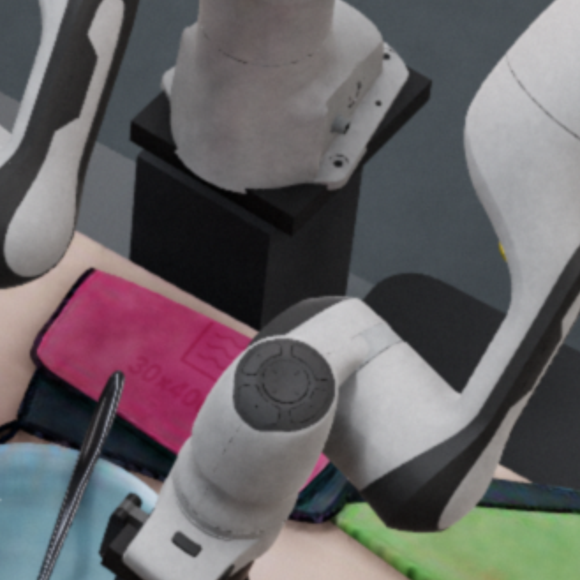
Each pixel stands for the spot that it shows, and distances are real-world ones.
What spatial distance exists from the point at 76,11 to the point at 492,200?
12.84 inches

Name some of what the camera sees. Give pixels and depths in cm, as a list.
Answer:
- silver ladle (103, 427): 330.1 cm

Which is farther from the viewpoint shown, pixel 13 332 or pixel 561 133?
pixel 13 332

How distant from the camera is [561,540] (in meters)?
3.39

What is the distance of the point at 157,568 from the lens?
2.96 meters

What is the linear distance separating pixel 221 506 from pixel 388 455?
12.1cm

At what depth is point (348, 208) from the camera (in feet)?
12.21

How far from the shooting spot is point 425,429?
2.94 meters

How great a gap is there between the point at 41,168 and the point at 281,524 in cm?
29.9

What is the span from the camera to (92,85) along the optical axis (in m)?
3.01

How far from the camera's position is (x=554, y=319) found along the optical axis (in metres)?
2.90

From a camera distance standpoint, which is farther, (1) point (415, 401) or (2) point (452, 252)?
(2) point (452, 252)

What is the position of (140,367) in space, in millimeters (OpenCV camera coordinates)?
(-121, 63, 3475)

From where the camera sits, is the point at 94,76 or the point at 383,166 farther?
the point at 383,166

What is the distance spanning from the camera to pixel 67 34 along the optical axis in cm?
298.2

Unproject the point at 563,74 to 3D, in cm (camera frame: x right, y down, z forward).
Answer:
(18.1, -14.2, 284.8)

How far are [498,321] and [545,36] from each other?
143.7 centimetres

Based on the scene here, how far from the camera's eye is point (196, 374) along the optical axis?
136.79 inches
